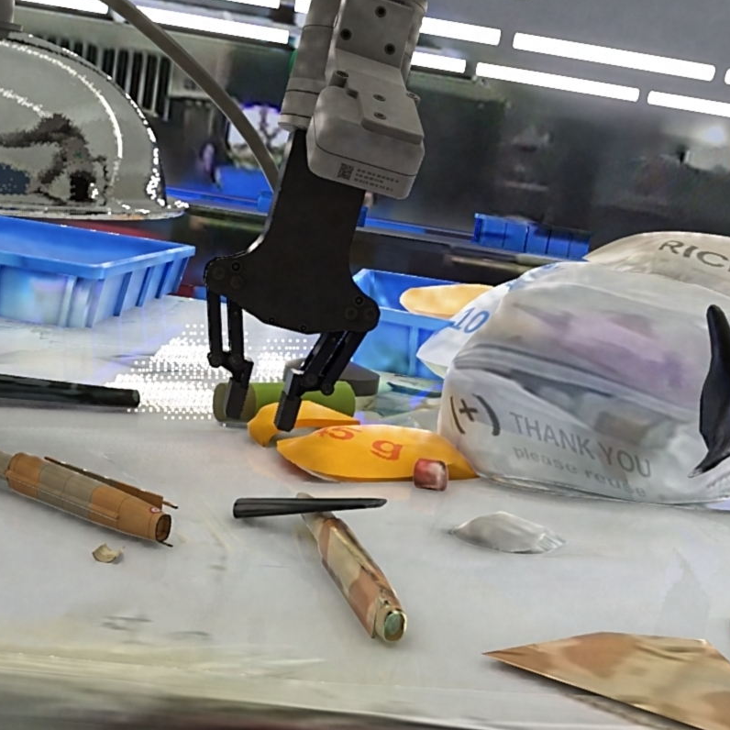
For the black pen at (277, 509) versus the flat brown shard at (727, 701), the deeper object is the black pen.
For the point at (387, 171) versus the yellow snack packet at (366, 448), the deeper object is the yellow snack packet at (366, 448).
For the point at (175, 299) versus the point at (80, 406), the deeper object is the point at (175, 299).
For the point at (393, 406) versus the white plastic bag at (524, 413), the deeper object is the point at (393, 406).
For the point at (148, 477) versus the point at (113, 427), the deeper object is the point at (113, 427).
